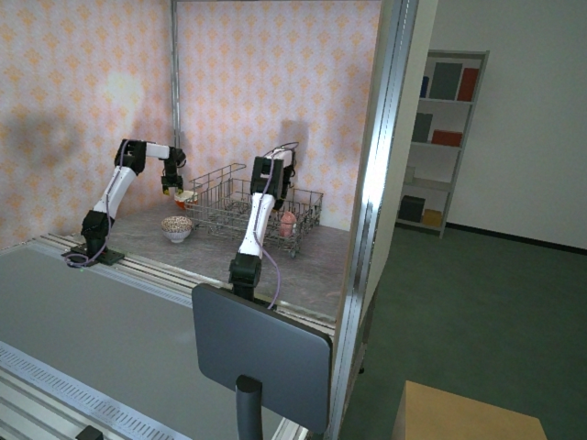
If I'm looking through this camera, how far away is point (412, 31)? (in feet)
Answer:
1.5 feet
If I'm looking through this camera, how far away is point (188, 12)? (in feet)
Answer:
5.5 feet
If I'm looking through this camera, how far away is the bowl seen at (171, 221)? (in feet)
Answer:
4.6 feet
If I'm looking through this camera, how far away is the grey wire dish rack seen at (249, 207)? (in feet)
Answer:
5.7 feet
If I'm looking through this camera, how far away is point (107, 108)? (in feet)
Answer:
4.9 feet
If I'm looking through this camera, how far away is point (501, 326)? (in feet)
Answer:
7.7 feet
